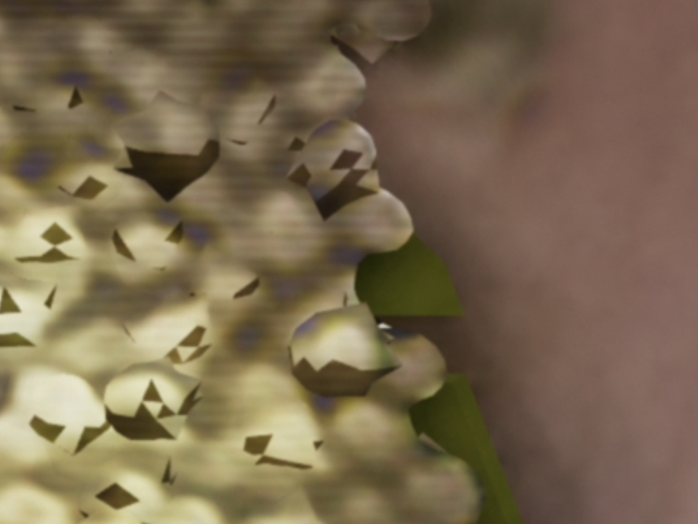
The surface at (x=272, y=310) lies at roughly 577 millimeters from the camera.
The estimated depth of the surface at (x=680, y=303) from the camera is 565 millimeters.
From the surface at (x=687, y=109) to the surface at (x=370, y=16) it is 77 millimeters.
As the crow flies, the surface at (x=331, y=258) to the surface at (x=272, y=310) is 14 millimeters.
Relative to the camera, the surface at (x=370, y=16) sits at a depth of 614 millimeters.
